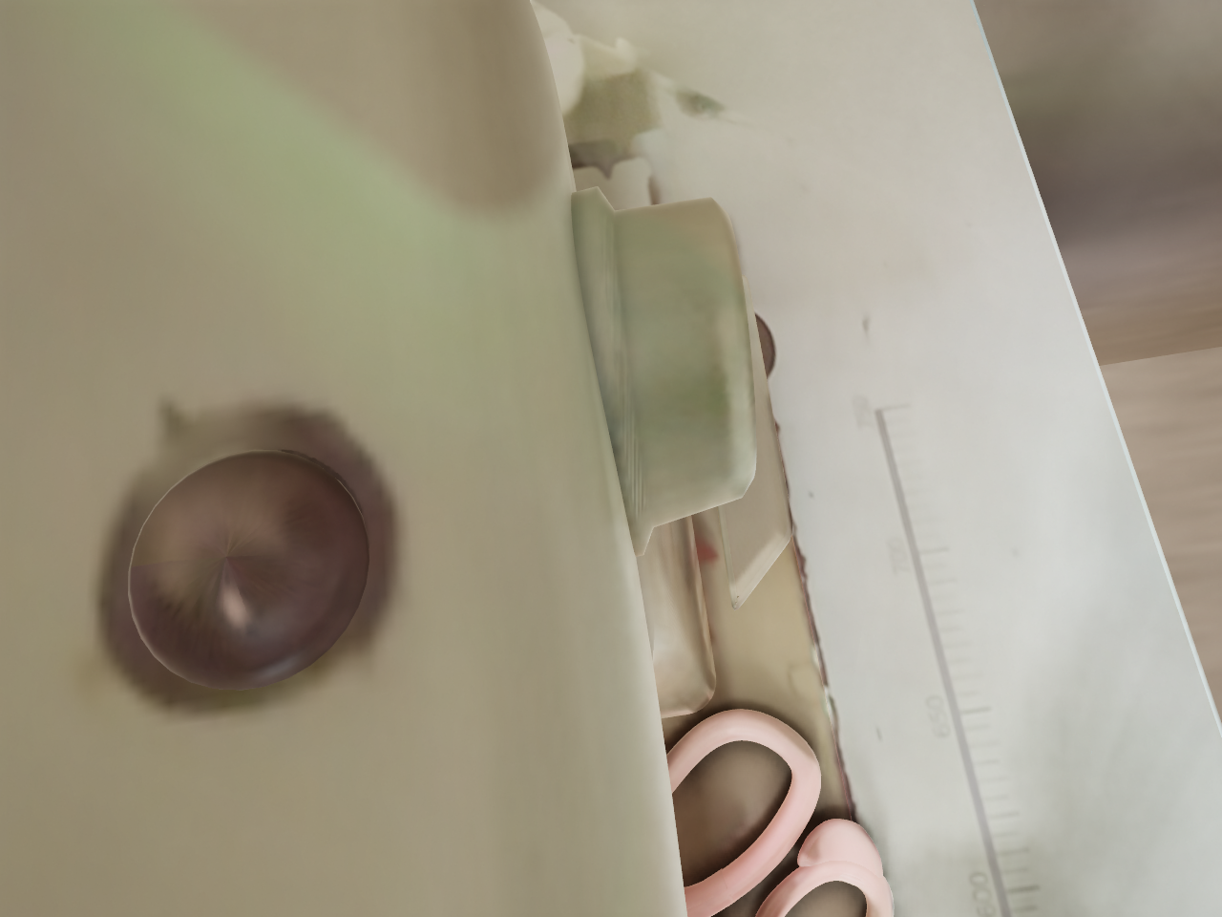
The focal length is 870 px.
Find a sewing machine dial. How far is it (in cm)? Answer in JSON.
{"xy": [656, 269], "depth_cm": 12.6}
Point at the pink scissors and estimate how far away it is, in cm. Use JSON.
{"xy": [778, 843], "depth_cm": 24.7}
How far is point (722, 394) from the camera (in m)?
0.126
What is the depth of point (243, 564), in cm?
7.3
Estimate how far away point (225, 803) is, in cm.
7.1
